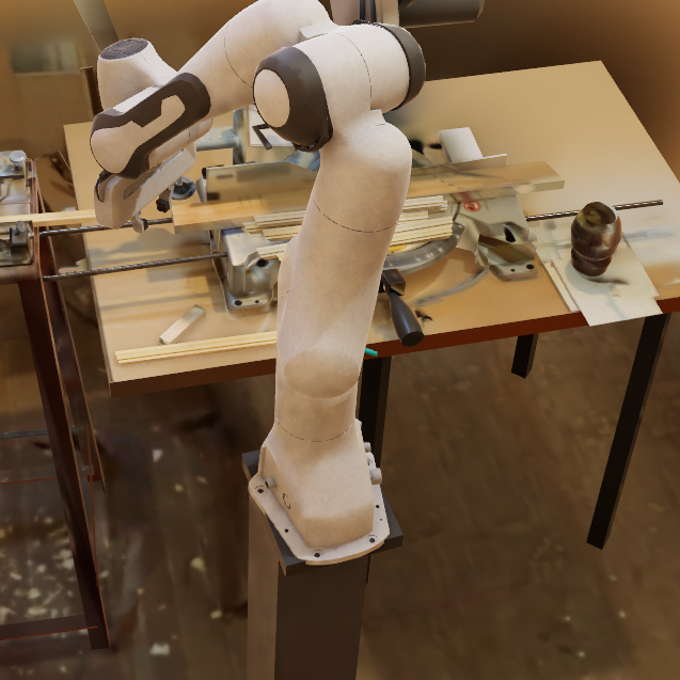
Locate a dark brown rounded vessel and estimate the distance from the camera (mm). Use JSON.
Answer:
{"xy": [589, 257], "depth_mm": 2472}

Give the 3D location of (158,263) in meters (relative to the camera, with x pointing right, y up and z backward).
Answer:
(-0.286, 0.121, -2.395)

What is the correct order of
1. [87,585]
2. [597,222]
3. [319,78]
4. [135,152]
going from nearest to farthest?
1. [319,78]
2. [135,152]
3. [597,222]
4. [87,585]

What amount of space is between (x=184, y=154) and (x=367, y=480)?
22.22 inches

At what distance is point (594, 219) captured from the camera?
245.3 centimetres

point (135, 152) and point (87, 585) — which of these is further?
point (87, 585)

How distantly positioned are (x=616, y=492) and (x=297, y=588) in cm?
95.5

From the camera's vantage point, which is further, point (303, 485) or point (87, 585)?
point (87, 585)

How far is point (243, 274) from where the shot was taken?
240.9cm

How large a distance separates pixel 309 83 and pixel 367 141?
0.100 m

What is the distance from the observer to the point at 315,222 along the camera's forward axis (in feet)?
5.910

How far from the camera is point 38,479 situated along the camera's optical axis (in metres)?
3.109

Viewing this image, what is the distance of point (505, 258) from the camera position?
2.516m

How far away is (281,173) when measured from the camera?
2.452 metres

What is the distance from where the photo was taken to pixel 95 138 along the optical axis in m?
2.012

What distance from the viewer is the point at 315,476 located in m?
2.069

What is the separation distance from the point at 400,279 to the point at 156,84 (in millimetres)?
539

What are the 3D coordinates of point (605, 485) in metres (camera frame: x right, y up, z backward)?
(0.519, -0.282, -3.002)
